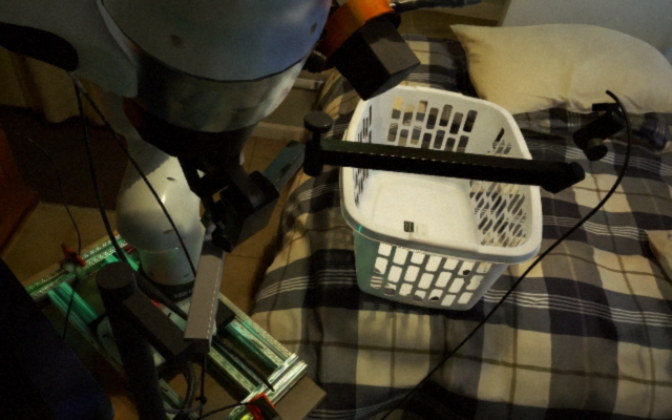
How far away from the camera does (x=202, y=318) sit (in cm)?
47.0

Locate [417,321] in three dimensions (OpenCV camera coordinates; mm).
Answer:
(177, 243, 1168)

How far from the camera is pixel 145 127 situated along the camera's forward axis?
26.4cm

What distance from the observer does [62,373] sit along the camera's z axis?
29.54 inches

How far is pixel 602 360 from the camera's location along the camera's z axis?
1162 mm

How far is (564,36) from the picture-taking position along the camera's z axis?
1.73 metres

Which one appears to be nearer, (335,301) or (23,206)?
(335,301)

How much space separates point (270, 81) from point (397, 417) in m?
1.23

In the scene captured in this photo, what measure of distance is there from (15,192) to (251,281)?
95.0cm

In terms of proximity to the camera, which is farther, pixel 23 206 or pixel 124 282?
pixel 23 206

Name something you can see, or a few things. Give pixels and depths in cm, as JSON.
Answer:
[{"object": "white laundry basket", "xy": [432, 257], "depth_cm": 130.0}]

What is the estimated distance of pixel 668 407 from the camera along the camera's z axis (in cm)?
114.4

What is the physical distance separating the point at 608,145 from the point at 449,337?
3.139ft

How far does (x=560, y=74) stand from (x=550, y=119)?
0.14 meters

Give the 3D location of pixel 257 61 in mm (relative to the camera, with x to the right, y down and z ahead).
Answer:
(-27, -52, 186)

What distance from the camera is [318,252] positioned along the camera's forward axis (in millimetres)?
1282

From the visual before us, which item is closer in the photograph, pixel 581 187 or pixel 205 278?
pixel 205 278

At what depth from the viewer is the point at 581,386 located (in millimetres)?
1146
